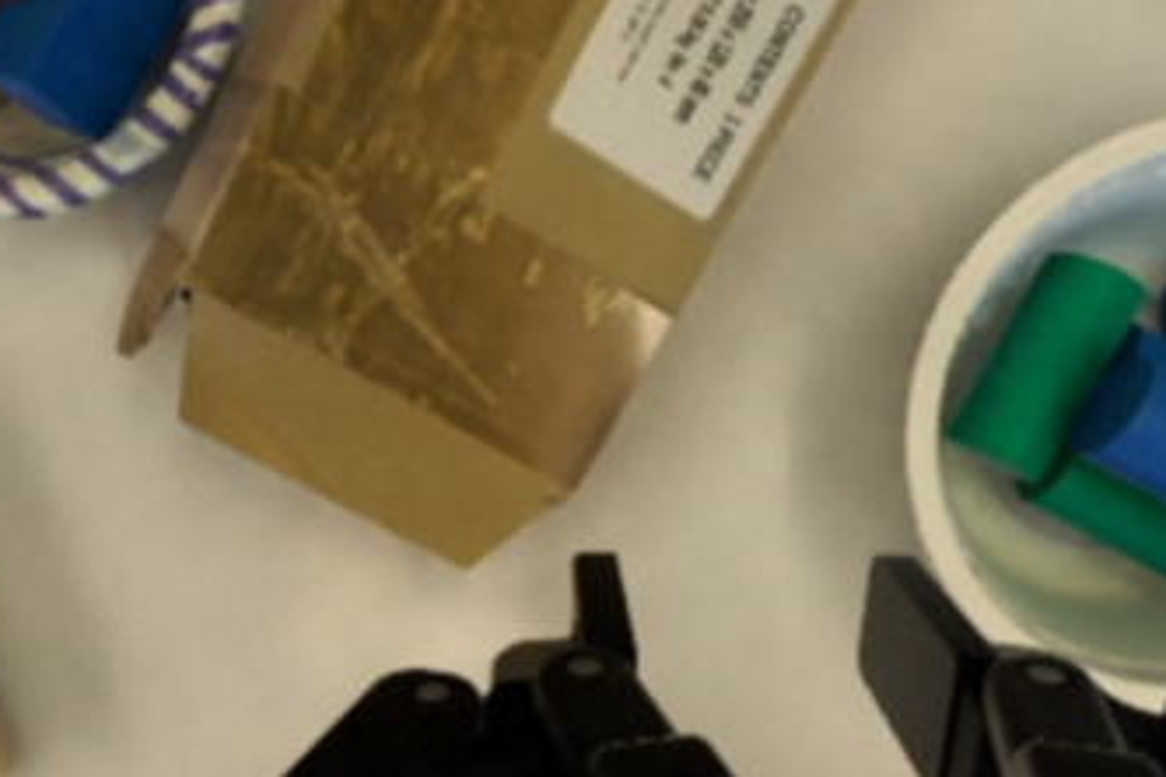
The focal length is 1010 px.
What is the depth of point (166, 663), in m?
0.34
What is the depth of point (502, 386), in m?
0.28
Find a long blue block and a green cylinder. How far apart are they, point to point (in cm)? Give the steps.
Long blue block: at (89, 71), depth ≈ 27.9 cm
Green cylinder: at (1024, 379), depth ≈ 28.3 cm
Difference across the image ≈ 27.3 cm
Depth difference = 28.3 − 27.9 = 0.4 cm
Straight-line distance = √(difference across the image² + depth difference²) = √(27.3² + 0.4²) = 27.3 cm
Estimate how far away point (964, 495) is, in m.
0.32
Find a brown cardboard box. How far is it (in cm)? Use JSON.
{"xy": [397, 145], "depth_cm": 25.9}
